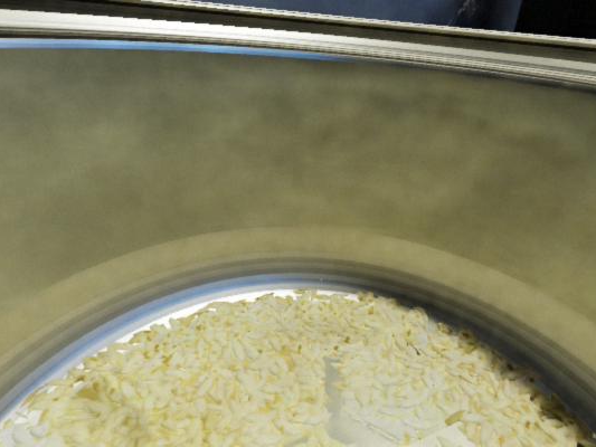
In camera coordinates, pixel (501, 91) has a depth of 4.5 in.
Relative to the camera, pixel (382, 116) sits at a depth of 5.1 in.
Pixel (470, 331) appears at a camera distance of 5.3 in.
